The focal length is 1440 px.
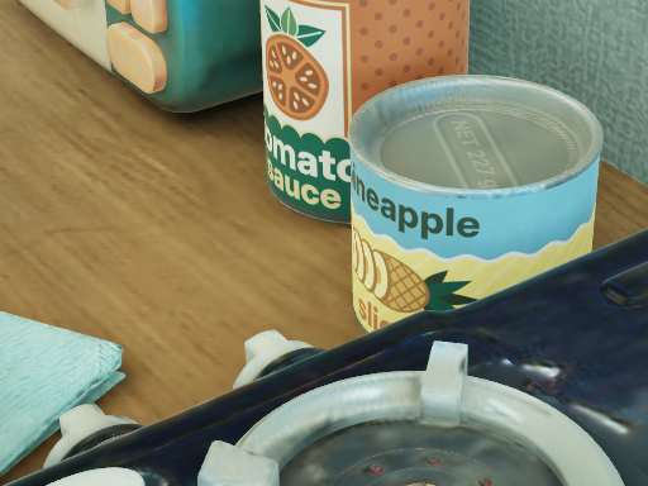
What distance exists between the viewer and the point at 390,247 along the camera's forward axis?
0.38 m

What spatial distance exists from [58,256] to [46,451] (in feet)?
0.30

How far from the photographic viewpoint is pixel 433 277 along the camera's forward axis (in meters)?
0.37

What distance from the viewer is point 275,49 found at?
1.420 feet

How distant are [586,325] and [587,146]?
0.07 m

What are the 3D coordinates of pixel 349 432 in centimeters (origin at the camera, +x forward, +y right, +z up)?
(29.1, 0.5, -3.8)

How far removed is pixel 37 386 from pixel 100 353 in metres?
0.02

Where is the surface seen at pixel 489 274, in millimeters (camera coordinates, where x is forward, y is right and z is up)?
(368, 42, -8)

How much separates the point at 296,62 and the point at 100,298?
90 mm

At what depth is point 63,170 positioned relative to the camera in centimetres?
48.6

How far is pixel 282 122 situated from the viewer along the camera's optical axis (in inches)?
17.45

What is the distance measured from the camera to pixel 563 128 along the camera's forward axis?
39.5cm

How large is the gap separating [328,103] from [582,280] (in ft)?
0.38

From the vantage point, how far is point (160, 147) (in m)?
0.50

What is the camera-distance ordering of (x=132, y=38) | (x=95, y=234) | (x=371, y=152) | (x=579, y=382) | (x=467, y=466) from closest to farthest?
(x=467, y=466)
(x=579, y=382)
(x=371, y=152)
(x=95, y=234)
(x=132, y=38)

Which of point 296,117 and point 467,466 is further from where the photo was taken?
point 296,117

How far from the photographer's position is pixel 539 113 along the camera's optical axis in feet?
1.32

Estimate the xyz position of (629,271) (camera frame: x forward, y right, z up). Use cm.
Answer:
(34.2, 7.3, -0.7)

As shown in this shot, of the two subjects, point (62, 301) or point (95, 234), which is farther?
point (95, 234)

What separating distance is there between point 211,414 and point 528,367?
70 mm

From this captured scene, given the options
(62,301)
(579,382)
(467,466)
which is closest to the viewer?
(467,466)

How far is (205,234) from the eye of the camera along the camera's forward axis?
44.9cm
